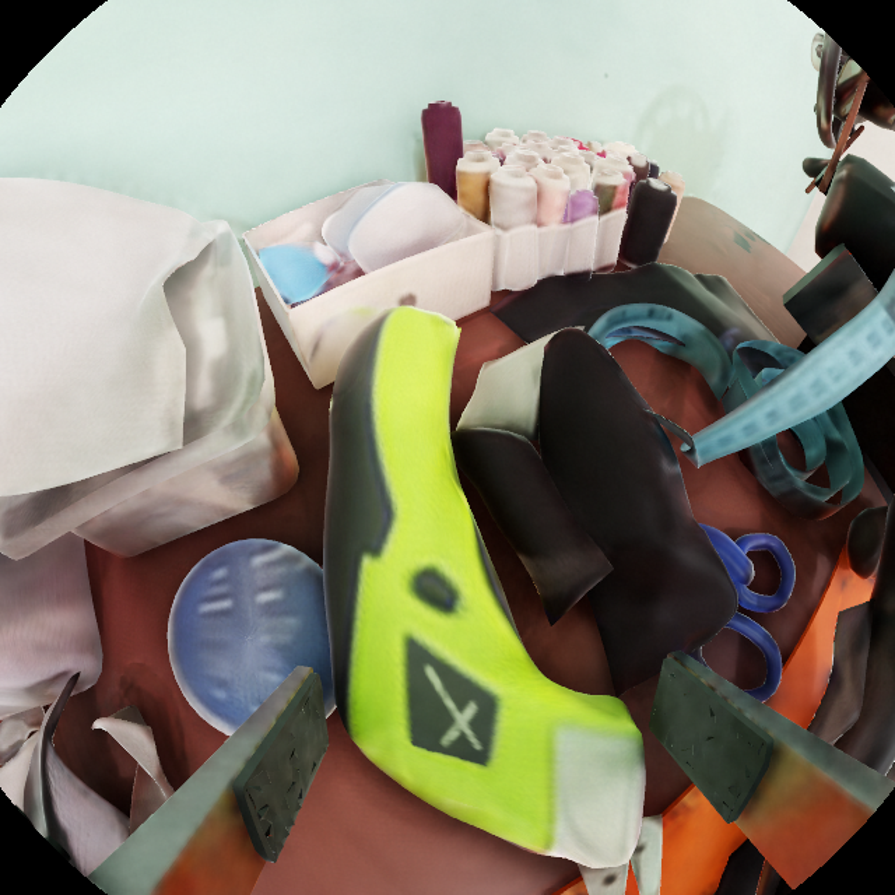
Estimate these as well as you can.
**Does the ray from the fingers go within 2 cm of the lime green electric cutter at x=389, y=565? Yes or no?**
no

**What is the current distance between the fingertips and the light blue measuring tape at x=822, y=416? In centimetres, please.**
21.6

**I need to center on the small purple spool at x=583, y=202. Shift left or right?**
right

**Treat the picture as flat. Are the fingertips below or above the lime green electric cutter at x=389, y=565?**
below

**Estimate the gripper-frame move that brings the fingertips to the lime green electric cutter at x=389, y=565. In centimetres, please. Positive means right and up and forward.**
(-2.7, 3.8, 1.0)

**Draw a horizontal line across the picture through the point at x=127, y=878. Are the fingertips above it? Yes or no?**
yes

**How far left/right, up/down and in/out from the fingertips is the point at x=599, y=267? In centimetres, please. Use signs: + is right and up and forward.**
(8.2, 18.7, 12.0)

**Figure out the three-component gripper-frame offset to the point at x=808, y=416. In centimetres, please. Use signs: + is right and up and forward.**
(11.5, 7.9, 1.0)

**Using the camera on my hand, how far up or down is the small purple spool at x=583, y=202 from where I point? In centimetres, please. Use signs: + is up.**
20.0

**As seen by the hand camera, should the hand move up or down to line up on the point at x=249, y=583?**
up

